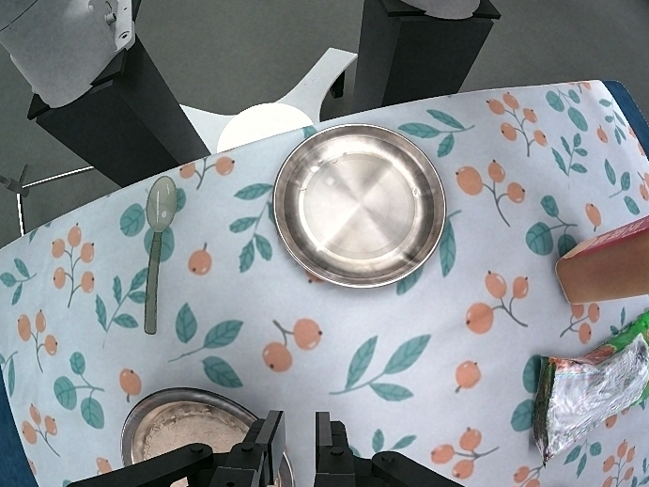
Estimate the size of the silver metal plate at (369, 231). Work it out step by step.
Real size ≈ 13.9 cm
Edge pixels: (272, 205), (447, 205)
Size in the image = 447 - 272 = 175 px
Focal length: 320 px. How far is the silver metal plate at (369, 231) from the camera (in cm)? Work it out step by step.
Depth = focal length * real size / size in the image = 320 * 13.9 / 175 = 25.4 cm
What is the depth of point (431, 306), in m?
0.238
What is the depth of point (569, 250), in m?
0.248
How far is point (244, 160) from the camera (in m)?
0.271
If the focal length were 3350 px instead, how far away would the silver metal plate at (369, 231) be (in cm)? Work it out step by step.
Depth = focal length * real size / size in the image = 3350 * 13.9 / 175 = 266.1 cm
